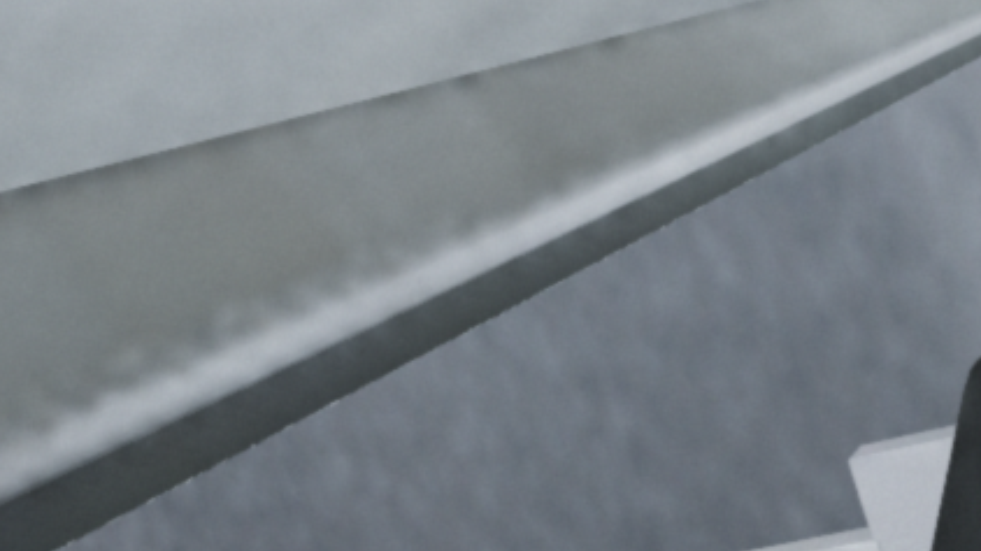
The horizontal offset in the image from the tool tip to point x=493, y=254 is 1.2 cm to the right.
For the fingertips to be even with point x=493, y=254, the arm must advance 12.7 cm.
